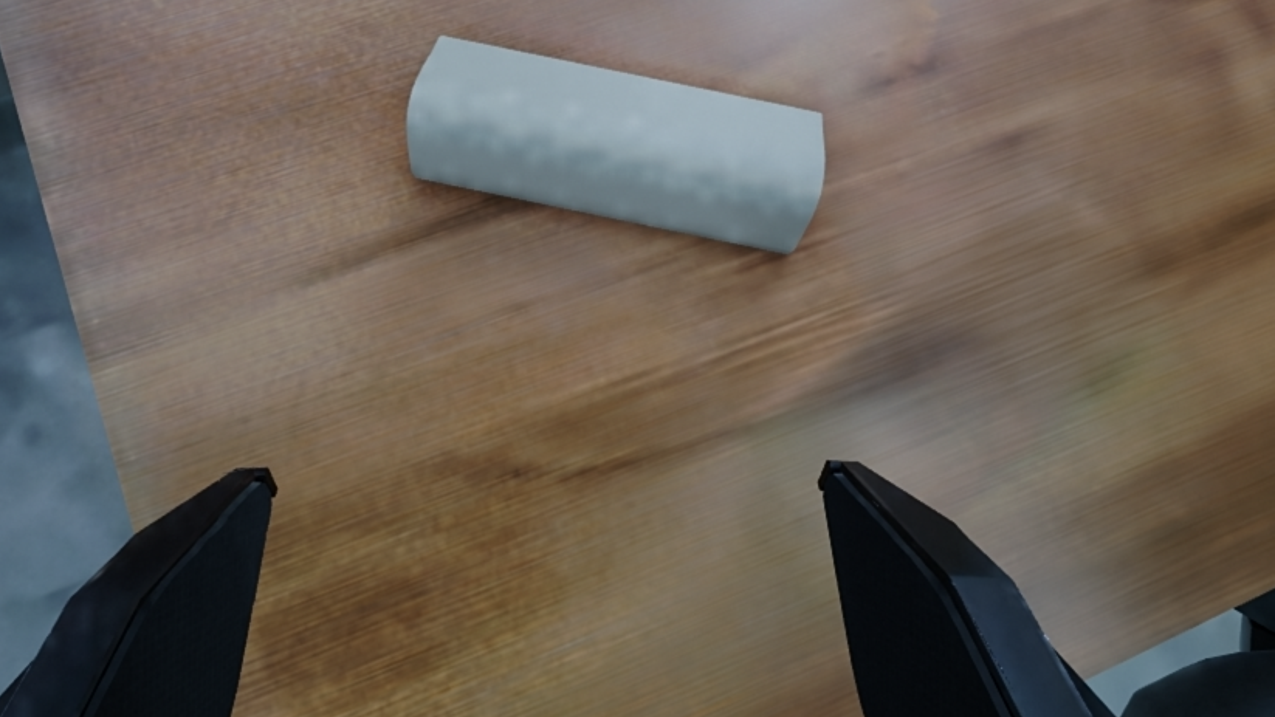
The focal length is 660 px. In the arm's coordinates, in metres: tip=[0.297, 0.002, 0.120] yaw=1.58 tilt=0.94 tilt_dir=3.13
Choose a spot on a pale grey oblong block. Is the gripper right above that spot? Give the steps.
Pale grey oblong block: at (529, 155)
Going straight down, the gripper lands at: (548, 502)
Error right in the picture ≈ -0.010 m
Error up in the picture ≈ 0.136 m
Picture right, in the arm's axes = (cos(yaw), sin(yaw)) = (cos(1.58), sin(1.58)) = (-0.009, 1.000)
Picture up, in the arm's axes = (-sin(yaw), cos(yaw)) = (-1.000, -0.009)
Move = error right × picture right + error up × picture up = -0.010 × (-0.009, 1.000) + 0.136 × (-1.000, -0.009) = (-0.136, -0.011) m
Goal = tip + move = (0.297, 0.002) + (-0.136, -0.011) = (0.161, -0.009) m
Length of the move = √((-0.136)² + (-0.011)²) = 0.136 m
Lined up (within 0.02 m)? 0.136 ≥ 0.02, so no
